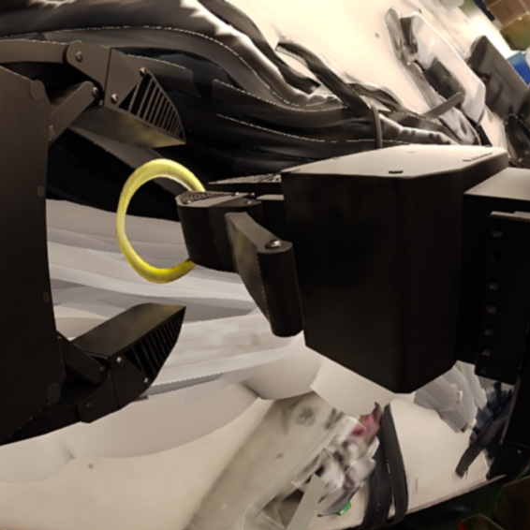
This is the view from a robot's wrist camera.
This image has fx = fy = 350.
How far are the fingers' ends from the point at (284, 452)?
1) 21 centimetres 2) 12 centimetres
1)
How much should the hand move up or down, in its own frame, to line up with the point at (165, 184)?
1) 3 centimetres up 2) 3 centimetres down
1)
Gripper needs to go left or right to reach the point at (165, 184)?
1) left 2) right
1)
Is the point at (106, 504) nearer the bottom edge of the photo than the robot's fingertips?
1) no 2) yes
2)
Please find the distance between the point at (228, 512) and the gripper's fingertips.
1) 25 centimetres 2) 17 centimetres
1)
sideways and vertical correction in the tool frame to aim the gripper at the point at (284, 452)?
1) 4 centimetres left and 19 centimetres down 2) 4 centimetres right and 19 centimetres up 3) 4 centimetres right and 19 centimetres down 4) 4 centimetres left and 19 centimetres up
3)
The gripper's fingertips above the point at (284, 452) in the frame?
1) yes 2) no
1)
